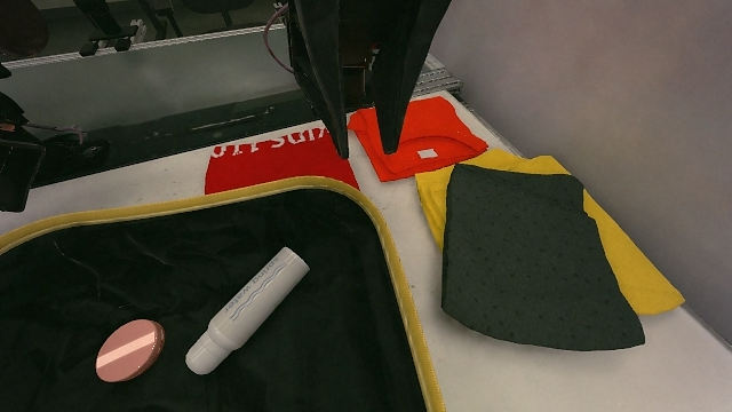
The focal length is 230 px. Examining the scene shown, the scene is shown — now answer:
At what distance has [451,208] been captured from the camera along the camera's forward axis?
32.8 centimetres

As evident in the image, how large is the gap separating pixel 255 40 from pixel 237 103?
0.352m

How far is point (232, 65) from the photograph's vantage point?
64.9 cm

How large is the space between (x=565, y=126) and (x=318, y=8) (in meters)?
0.489

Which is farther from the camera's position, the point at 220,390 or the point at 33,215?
the point at 33,215

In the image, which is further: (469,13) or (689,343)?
(469,13)

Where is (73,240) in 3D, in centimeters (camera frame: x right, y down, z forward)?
(-30.0, 3.6, 23.6)

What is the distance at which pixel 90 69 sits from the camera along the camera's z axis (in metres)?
0.639

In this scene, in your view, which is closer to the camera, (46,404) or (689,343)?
(46,404)

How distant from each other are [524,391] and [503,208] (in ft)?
0.720

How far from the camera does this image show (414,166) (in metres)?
0.423

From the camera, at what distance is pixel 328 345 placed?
0.258 meters

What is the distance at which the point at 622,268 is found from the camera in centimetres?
29.7

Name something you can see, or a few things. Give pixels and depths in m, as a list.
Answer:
- white bottle [231,332]: 0.233 m
- dark folded cloth [510,240]: 0.308 m

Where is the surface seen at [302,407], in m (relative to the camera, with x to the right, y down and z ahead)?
(-0.062, 0.197, 0.224)

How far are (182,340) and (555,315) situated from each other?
16.57 inches

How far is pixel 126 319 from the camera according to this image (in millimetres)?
264

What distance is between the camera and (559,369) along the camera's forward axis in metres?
0.265
